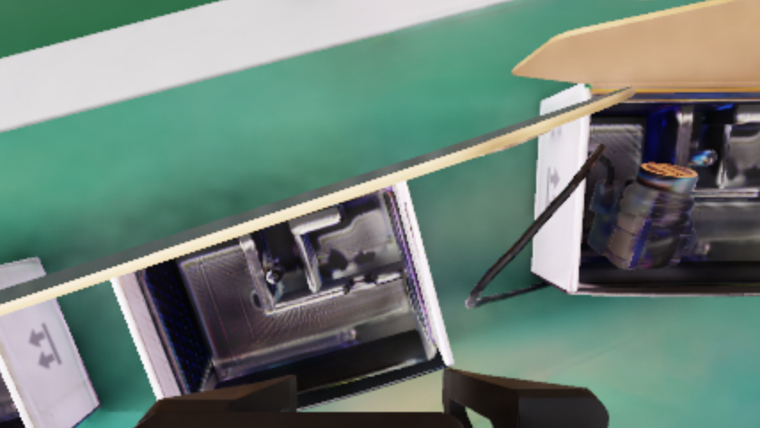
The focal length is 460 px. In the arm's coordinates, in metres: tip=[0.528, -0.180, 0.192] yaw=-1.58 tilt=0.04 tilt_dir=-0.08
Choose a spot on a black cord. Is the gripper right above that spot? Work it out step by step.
Black cord: pixel (540, 222)
Spot straight below the gripper: (367, 298)
Gap right in the picture ≈ 0.072 m
Gap up in the picture ≈ 0.062 m
Picture right, in the arm's axes = (cos(yaw), sin(yaw)) = (cos(-1.58), sin(-1.58)) = (-0.009, -1.000)
Picture up, in the arm's axes = (-sin(yaw), cos(yaw)) = (1.000, -0.009)
Move = gap right × picture right + gap up × picture up = 0.072 × (-0.009, -1.000) + 0.062 × (1.000, -0.009) = (0.061, -0.073) m
Target = tip + move = (0.528, -0.180) + (0.061, -0.073) = (0.589, -0.253) m
Length of the move = √(0.061² + (-0.073)²) = 0.095 m
Lined up (within 0.02 m)? 0.095 ≥ 0.02, so no
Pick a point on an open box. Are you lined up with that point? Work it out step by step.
Open box: pixel (162, 384)
Spot straight below the gripper: (367, 298)
Gap right in the picture ≈ -0.121 m
Gap up in the picture ≈ -0.038 m
Picture right, in the arm's axes = (cos(yaw), sin(yaw)) = (cos(-1.58), sin(-1.58)) = (-0.009, -1.000)
Picture up, in the arm's axes = (-sin(yaw), cos(yaw)) = (1.000, -0.009)
Move = gap right × picture right + gap up × picture up = -0.121 × (-0.009, -1.000) + (-0.038) × (1.000, -0.009) = (-0.037, 0.121) m
Target = tip + move = (0.528, -0.180) + (-0.037, 0.121) = (0.491, -0.059) m
Length of the move = √((-0.037)² + 0.121²) = 0.127 m
Lined up (within 0.02 m)? 0.127 ≥ 0.02, so no
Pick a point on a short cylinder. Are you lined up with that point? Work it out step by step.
Short cylinder: pixel (686, 185)
Spot straight below the gripper: (367, 298)
Gap right in the picture ≈ 0.171 m
Gap up in the picture ≈ 0.077 m
Picture right, in the arm's axes = (cos(yaw), sin(yaw)) = (cos(-1.58), sin(-1.58)) = (-0.009, -1.000)
Picture up, in the arm's axes = (-sin(yaw), cos(yaw)) = (1.000, -0.009)
Move = gap right × picture right + gap up × picture up = 0.171 × (-0.009, -1.000) + 0.077 × (1.000, -0.009) = (0.075, -0.172) m
Target = tip + move = (0.528, -0.180) + (0.075, -0.172) = (0.603, -0.352) m
Length of the move = √(0.075² + (-0.172)²) = 0.188 m
Lined up (within 0.02 m)? 0.188 ≥ 0.02, so no
